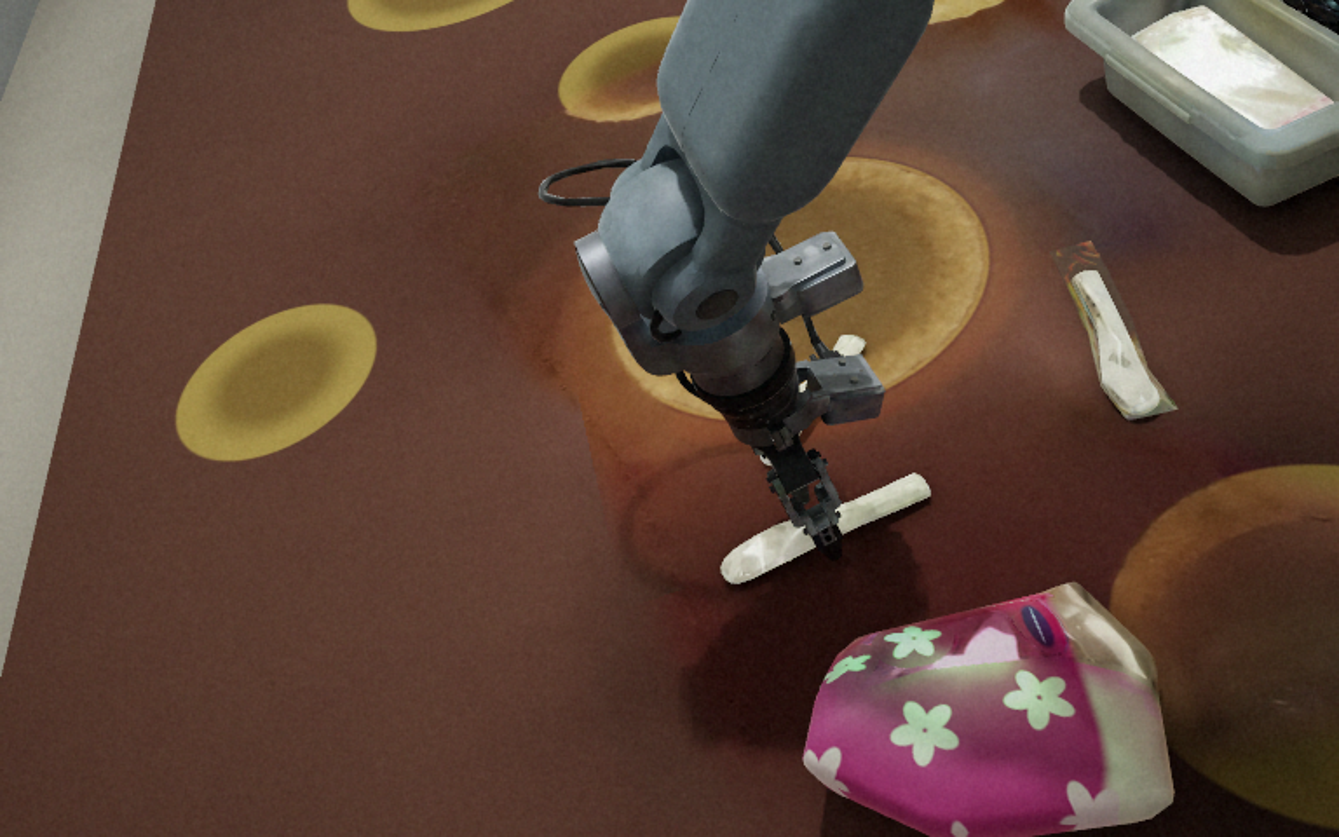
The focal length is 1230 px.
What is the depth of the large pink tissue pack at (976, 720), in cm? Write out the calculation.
Physical size ≈ 21.5 cm
Endpoints: (805, 745), (1159, 694)
Size in pixels = √((1159 - 805)² + (745 - 694)²) = 358 px
Distance from the camera = focal length · physical size / size in pixels = 1230 · 21.5 / 358 = 73.9 cm
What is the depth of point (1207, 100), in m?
1.021
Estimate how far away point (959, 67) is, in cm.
131.5
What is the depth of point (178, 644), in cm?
104.9
